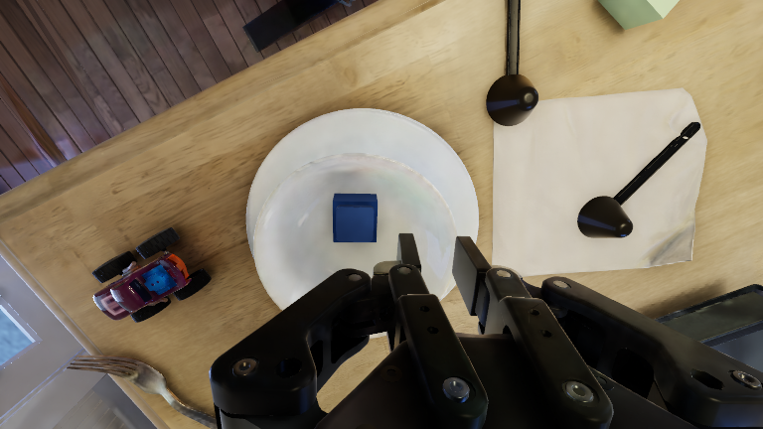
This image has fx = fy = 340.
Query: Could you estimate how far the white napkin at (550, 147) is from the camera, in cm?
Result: The depth is 25.7 centimeters.
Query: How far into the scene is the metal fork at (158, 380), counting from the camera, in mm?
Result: 304 millimeters from the camera.
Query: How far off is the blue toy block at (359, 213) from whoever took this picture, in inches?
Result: Maybe 9.3 inches.
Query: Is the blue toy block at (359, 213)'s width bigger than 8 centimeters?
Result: No.
